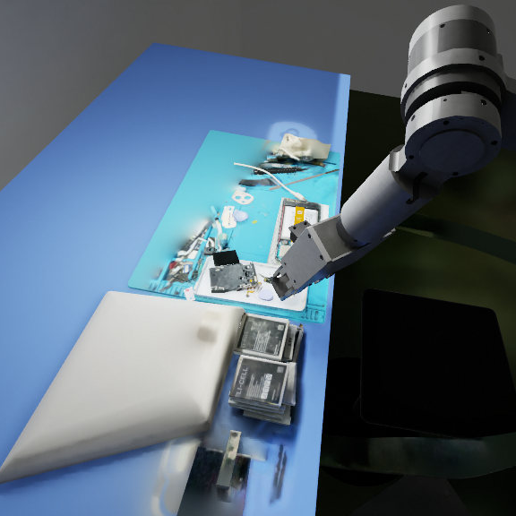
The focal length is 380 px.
- grip width for the battery located at column 251, row 342: 6.1cm
- the battery located at column 251, row 342 depth (from camera): 47.4cm
- the battery located at column 251, row 342 → the office chair located at column 369, row 406 length: 42.3cm
